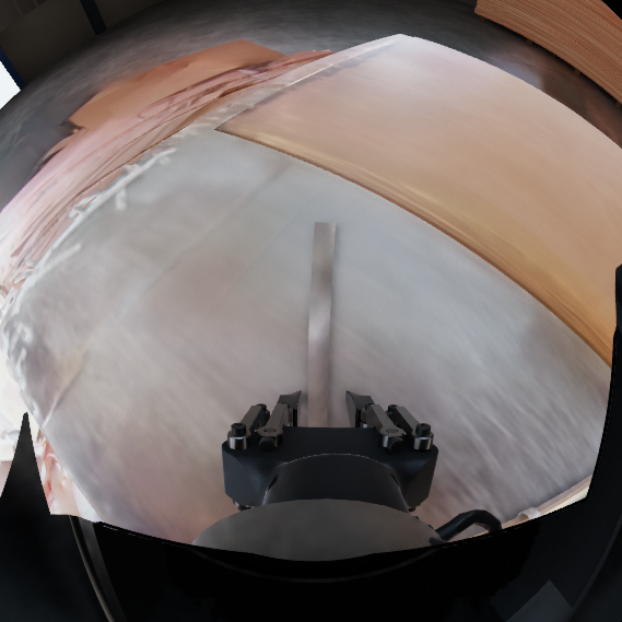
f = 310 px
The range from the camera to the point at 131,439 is 0.218 m.
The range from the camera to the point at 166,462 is 0.213 m.
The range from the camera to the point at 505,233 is 0.290 m.
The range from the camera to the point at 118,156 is 0.987 m.
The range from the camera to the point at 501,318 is 0.255 m.
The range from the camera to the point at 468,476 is 0.208 m.
